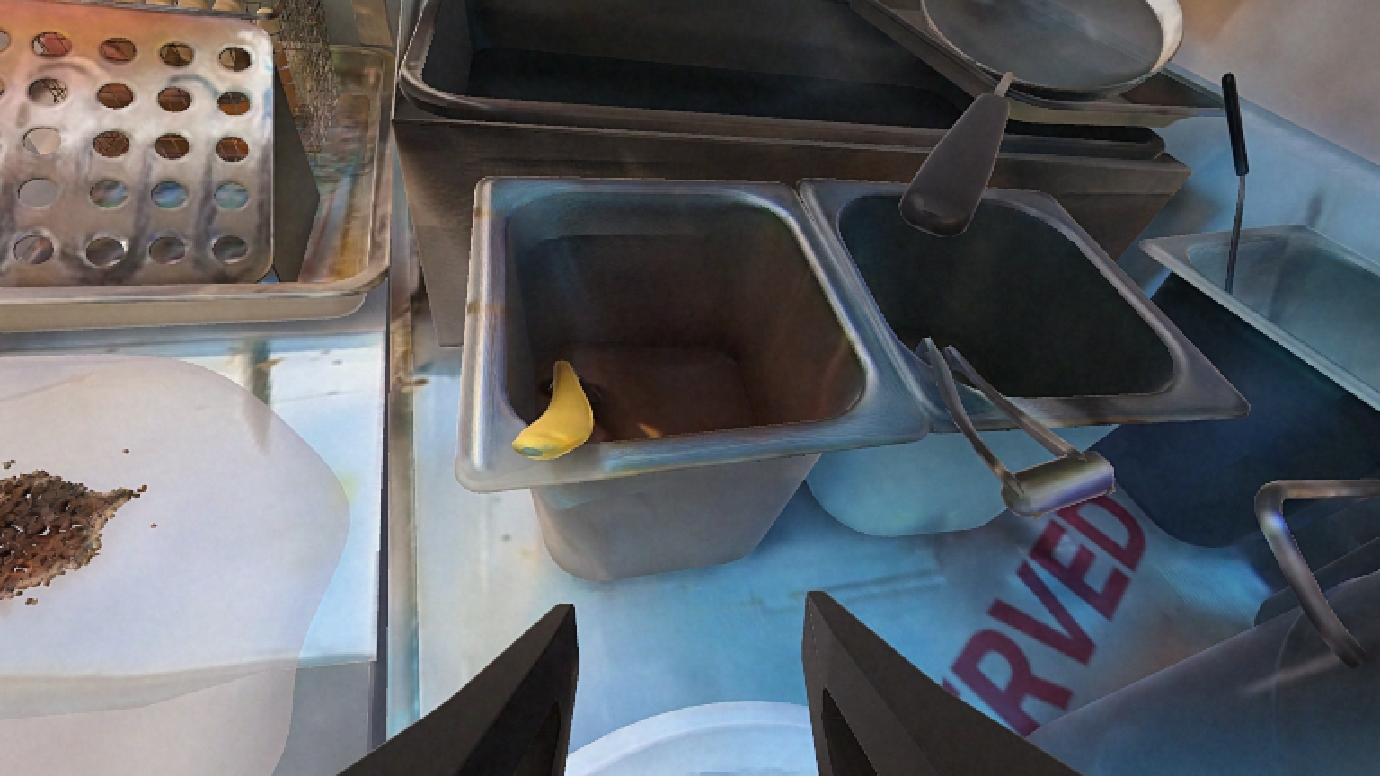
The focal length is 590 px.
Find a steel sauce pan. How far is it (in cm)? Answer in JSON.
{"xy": [732, 394], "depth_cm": 34.6}
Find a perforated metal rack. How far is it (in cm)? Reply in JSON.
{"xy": [274, 173], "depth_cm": 37.9}
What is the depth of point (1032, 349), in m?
0.35
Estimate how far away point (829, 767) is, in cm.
8.2
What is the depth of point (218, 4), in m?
0.49
